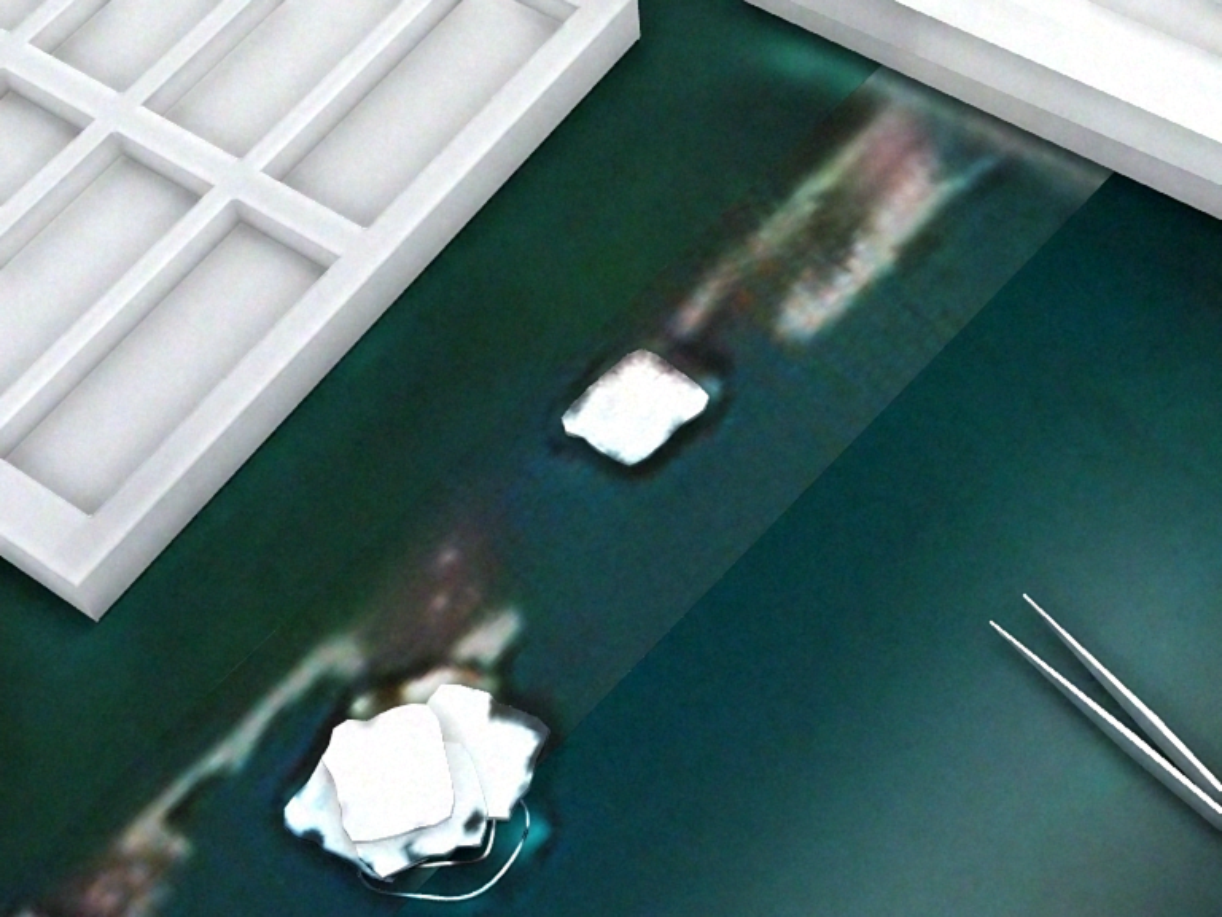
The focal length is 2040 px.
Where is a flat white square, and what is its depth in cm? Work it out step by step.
Position in the image: (392, 801)
Opposite edges: (335, 788), (447, 759)
Size in pixels = sqrt((447 - 335)^2 + (788 - 759)^2) = 116 px
True size ≈ 3.2 cm
Distance = focal length * true size / size in pixels = 2040 * 3.2 / 116 = 56.3 cm
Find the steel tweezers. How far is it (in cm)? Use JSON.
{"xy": [1211, 798], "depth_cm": 55.6}
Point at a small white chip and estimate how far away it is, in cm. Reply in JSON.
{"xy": [643, 424], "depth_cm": 63.4}
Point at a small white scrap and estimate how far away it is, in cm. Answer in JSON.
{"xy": [309, 823], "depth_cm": 56.9}
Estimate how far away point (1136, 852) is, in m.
0.552
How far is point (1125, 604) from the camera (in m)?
0.592
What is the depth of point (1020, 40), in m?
0.642
